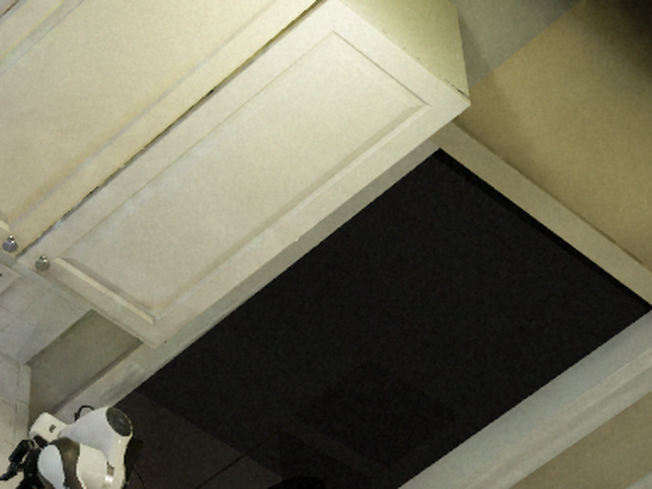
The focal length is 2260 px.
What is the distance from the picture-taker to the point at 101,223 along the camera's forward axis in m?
4.511

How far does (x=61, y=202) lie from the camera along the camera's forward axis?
4461 mm

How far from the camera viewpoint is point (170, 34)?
4194mm

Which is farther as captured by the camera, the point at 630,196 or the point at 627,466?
the point at 627,466

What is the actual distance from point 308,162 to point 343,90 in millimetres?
189

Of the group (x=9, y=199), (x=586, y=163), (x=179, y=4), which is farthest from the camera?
(x=586, y=163)

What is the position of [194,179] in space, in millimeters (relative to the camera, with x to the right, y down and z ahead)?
(-258, -128, 4434)

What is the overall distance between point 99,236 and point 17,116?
345 millimetres

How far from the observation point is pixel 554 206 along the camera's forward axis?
4.924 meters

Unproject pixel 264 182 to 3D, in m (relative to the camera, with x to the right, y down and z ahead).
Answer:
(-0.122, -0.122, 4.448)

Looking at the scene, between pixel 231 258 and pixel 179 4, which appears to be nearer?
pixel 179 4

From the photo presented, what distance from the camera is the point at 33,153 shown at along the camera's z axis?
437.2 centimetres

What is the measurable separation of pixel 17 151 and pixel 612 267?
1.432 meters

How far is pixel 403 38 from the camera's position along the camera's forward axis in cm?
428.2

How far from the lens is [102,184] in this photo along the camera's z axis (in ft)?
14.602

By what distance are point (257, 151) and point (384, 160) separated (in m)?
0.250

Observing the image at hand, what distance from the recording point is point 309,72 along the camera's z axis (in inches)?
167.97
